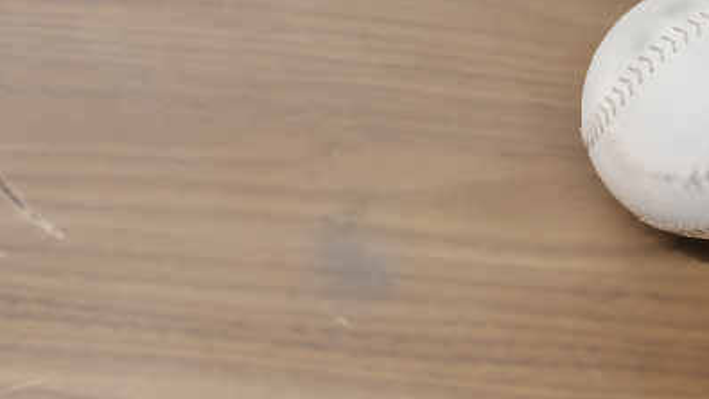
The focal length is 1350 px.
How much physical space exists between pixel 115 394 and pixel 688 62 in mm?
183

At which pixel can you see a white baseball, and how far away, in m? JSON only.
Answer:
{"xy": [697, 78], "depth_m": 0.355}

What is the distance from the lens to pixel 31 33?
0.45 meters

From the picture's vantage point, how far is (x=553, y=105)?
0.43 metres

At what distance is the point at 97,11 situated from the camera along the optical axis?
1.480ft

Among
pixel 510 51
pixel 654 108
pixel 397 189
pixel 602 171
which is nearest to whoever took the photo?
pixel 654 108

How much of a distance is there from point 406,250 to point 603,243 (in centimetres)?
6.0

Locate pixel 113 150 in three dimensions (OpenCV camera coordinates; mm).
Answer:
(-75, -15, 424)

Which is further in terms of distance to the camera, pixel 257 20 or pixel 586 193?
pixel 257 20

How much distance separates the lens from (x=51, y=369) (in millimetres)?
387

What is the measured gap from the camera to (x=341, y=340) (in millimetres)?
392

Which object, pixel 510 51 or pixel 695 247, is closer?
pixel 695 247

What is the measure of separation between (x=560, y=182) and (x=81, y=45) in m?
0.16

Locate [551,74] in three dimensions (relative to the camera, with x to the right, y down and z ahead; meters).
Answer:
(0.064, -0.041, 0.440)

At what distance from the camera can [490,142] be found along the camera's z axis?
0.43 metres

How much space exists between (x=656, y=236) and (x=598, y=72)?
61 mm

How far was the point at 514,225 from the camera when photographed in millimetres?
412

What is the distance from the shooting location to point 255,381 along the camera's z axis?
386mm
